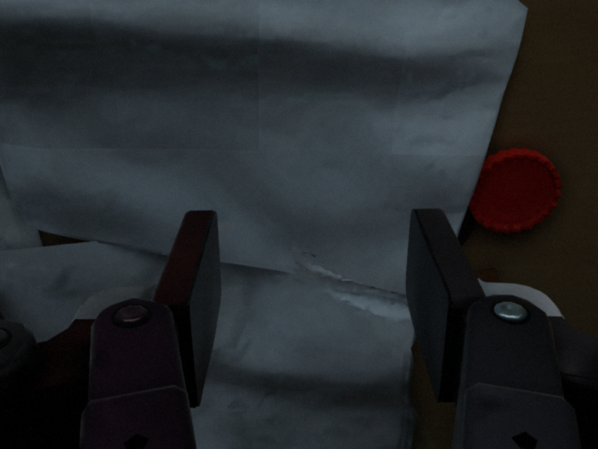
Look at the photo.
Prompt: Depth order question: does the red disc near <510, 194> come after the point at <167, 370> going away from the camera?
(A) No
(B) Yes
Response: (B) Yes

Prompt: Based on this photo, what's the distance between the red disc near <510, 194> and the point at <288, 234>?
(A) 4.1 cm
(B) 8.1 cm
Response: (B) 8.1 cm

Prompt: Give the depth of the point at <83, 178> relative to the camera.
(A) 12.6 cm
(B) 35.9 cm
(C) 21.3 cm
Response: (C) 21.3 cm

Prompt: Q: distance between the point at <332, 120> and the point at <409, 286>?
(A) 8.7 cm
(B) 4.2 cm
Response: (A) 8.7 cm

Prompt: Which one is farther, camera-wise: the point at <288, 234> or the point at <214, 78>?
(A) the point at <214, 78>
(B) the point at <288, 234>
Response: (B) the point at <288, 234>

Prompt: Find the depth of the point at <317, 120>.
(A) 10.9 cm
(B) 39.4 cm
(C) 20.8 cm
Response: (C) 20.8 cm

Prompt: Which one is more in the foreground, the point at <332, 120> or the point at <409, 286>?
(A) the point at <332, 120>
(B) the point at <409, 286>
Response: (B) the point at <409, 286>

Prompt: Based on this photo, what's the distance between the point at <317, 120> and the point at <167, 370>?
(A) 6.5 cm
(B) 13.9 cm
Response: (B) 13.9 cm

